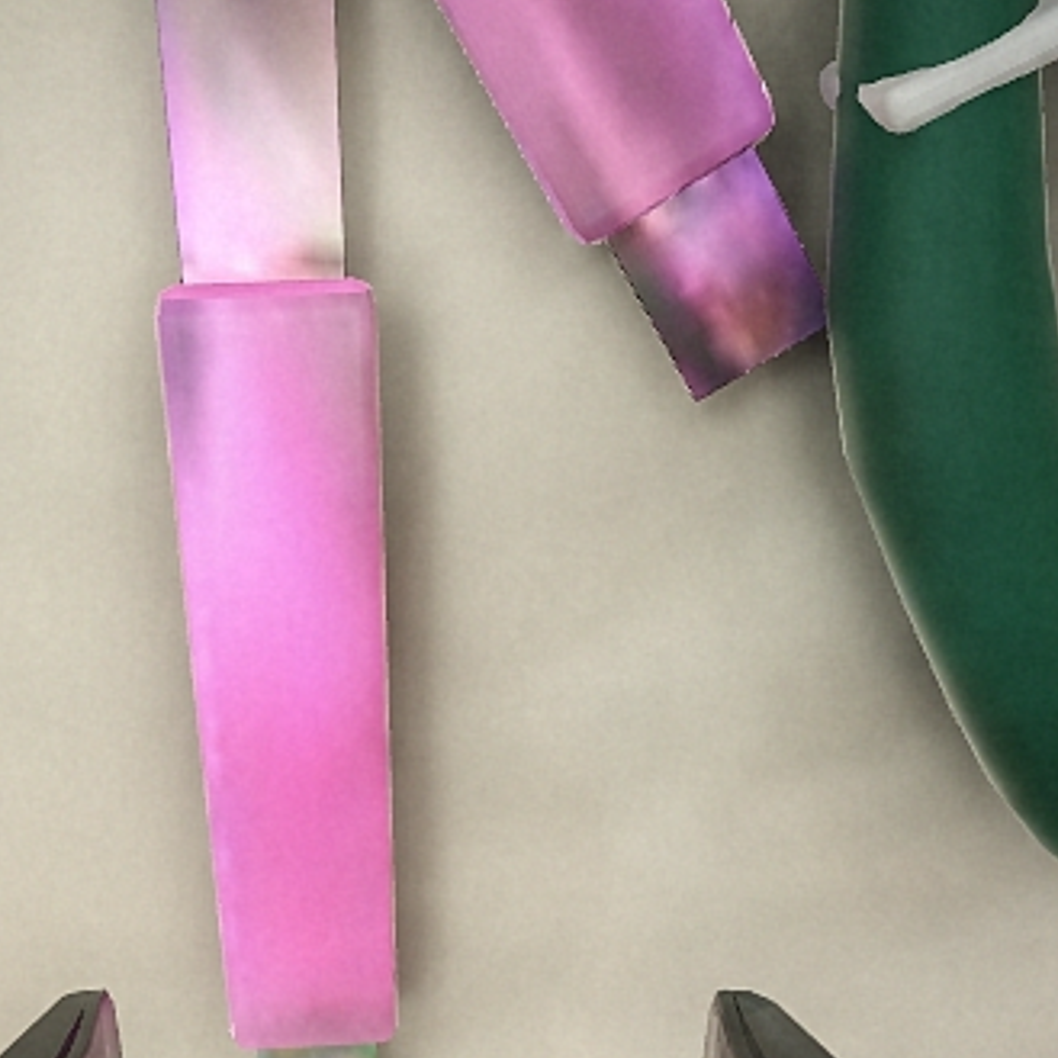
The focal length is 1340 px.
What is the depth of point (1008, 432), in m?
0.09
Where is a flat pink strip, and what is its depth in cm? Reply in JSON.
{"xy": [258, 255], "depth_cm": 8.9}
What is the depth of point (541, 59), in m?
0.08
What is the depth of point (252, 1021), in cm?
11.8
